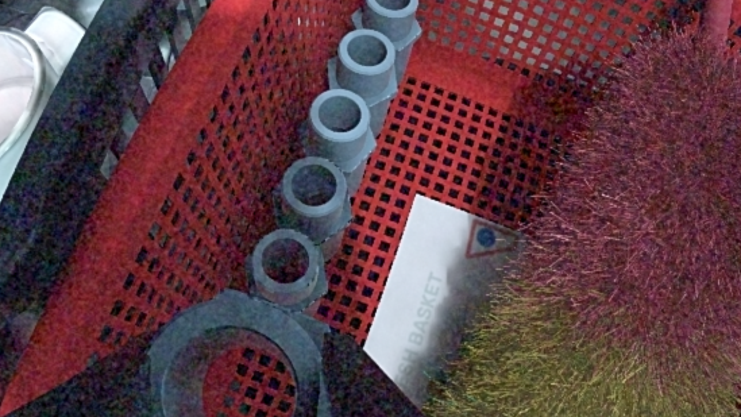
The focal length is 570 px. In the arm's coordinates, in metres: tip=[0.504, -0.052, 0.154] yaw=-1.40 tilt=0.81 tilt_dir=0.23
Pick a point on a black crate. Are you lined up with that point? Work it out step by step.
Black crate: pixel (47, 193)
Going straight down, the gripper lands at: (294, 409)
Error right in the picture ~ -0.052 m
Error up in the picture ~ 0.042 m
Picture right, in the arm's axes = (cos(yaw), sin(yaw)) = (cos(-1.40), sin(-1.40)) = (0.170, -0.985)
Picture up, in the arm's axes = (-sin(yaw), cos(yaw)) = (0.985, 0.170)
Move = error right * picture right + error up * picture up = -0.052 * (0.170, -0.985) + 0.042 * (0.985, 0.170) = (0.033, 0.058) m
Goal = tip + move = (0.504, -0.052) + (0.033, 0.058) = (0.537, 0.006) m
Length of the move = sqrt(0.033**2 + 0.058**2) = 0.067 m
Lined up (within 0.02 m)? 0.067 >= 0.02, so no
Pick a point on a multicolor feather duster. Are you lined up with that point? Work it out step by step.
Multicolor feather duster: pixel (660, 154)
Going straight down, the gripper lands at: (294, 409)
Error right in the picture ~ 0.128 m
Error up in the picture ~ 0.070 m
Picture right, in the arm's axes = (cos(yaw), sin(yaw)) = (cos(-1.40), sin(-1.40)) = (0.170, -0.985)
Picture up, in the arm's axes = (-sin(yaw), cos(yaw)) = (0.985, 0.170)
Move = error right * picture right + error up * picture up = 0.128 * (0.170, -0.985) + 0.070 * (0.985, 0.170) = (0.091, -0.114) m
Goal = tip + move = (0.504, -0.052) + (0.091, -0.114) = (0.595, -0.166) m
Length of the move = sqrt(0.091**2 + (-0.114)**2) = 0.146 m
Lined up (within 0.02 m)? 0.146 >= 0.02, so no
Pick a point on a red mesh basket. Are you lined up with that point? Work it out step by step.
Red mesh basket: pixel (425, 311)
Going straight down, the gripper lands at: (294, 409)
Error right in the picture ~ 0.061 m
Error up in the picture ~ 0.044 m
Picture right, in the arm's axes = (cos(yaw), sin(yaw)) = (cos(-1.40), sin(-1.40)) = (0.170, -0.985)
Picture up, in the arm's axes = (-sin(yaw), cos(yaw)) = (0.985, 0.170)
Move = error right * picture right + error up * picture up = 0.061 * (0.170, -0.985) + 0.044 * (0.985, 0.170) = (0.054, -0.053) m
Goal = tip + move = (0.504, -0.052) + (0.054, -0.053) = (0.558, -0.105) m
Length of the move = sqrt(0.054**2 + (-0.053)**2) = 0.076 m
Lined up (within 0.02 m)? 0.076 >= 0.02, so no
